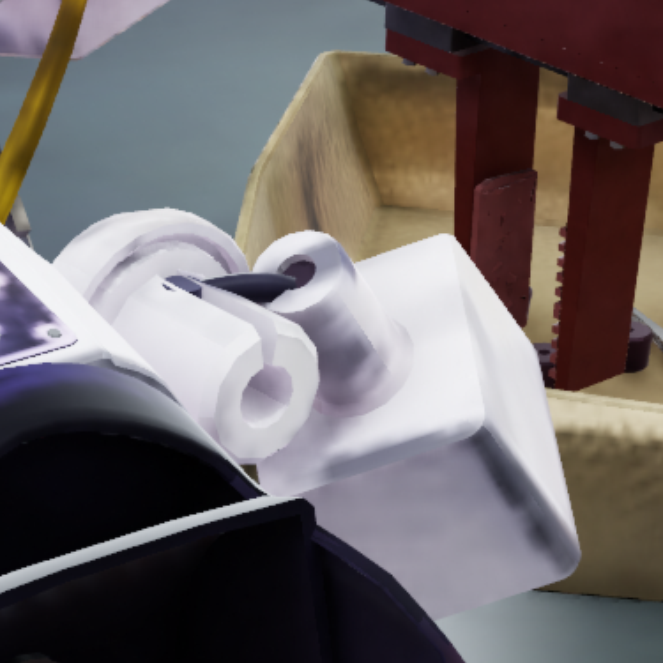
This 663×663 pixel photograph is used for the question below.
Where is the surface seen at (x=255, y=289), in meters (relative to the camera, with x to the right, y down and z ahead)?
(-0.014, -0.008, 0.840)

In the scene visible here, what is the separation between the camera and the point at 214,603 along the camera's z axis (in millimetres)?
763

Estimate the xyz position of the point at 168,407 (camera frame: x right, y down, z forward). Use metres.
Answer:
(-0.027, 0.013, 0.758)

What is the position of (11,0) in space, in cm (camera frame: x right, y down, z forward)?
(-7.8, -8.0, 110.8)

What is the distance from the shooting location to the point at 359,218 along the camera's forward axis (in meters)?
1.239

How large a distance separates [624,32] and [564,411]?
0.309 ft

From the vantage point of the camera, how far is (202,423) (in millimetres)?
818

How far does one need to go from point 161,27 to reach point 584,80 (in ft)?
1.073

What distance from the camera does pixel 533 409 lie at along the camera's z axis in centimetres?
89.6

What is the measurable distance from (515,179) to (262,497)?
16.12 inches

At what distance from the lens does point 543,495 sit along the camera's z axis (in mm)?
877

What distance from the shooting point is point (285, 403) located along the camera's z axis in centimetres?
82.8

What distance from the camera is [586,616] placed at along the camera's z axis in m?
1.050

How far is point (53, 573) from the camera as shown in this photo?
2.323ft

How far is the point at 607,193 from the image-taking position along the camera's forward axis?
43.78 inches
